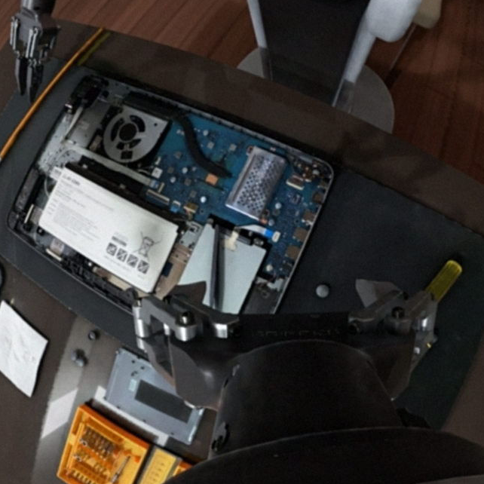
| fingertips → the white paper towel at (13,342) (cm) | 40.1 |
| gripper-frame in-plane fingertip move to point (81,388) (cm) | left: 25.1 and down: 18.5 |
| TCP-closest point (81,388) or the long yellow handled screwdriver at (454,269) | long yellow handled screwdriver at (454,269) |
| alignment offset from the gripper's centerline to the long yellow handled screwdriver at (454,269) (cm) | right: 20.9 and down: 2.7 |
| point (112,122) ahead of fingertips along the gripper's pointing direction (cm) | 15.7 |
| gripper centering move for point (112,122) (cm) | left: 20.7 and up: 15.1 |
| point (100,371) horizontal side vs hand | left |
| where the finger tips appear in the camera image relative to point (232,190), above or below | below |
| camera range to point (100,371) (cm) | 32.5 |
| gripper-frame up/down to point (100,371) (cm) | down: 15.6 |
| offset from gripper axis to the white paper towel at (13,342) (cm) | left: 36.4 and down: 14.0 |
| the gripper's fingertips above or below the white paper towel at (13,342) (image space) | above |
